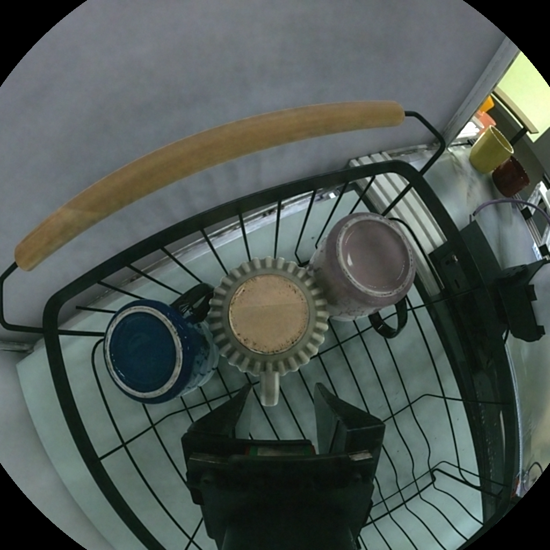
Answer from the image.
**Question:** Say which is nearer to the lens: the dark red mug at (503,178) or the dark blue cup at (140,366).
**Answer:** The dark blue cup.

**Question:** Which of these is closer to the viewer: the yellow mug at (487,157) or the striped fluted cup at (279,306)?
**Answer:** The striped fluted cup.

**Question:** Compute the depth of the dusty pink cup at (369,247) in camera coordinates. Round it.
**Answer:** 0.17m.

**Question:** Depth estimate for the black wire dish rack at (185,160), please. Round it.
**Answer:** 0.09m.

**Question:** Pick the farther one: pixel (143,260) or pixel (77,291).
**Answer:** Pixel (143,260).

